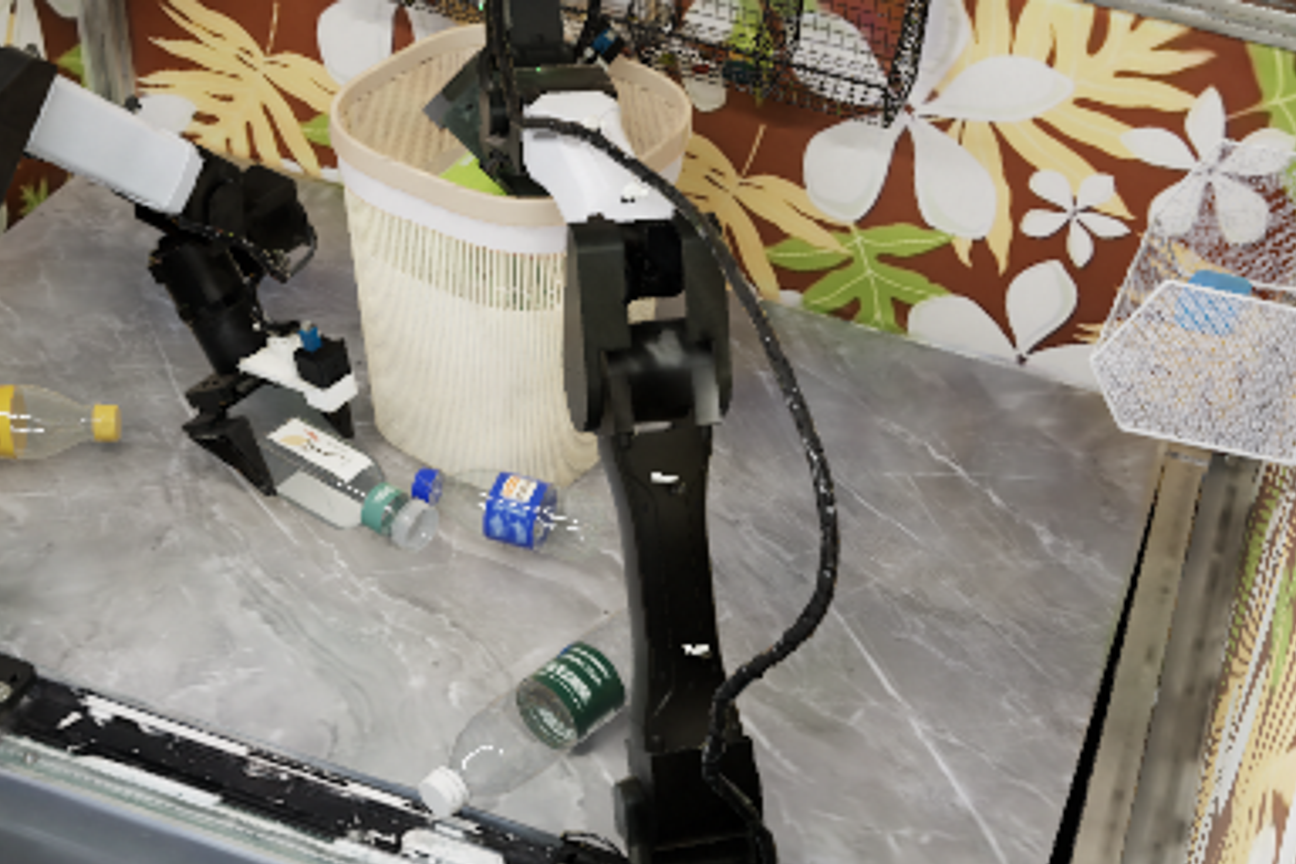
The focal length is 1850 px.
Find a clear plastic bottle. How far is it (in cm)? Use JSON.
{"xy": [325, 460], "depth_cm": 148.0}
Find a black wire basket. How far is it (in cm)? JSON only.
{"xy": [788, 11], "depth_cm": 154.2}
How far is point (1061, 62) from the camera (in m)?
1.586
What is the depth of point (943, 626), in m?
1.486
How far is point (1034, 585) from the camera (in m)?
1.531
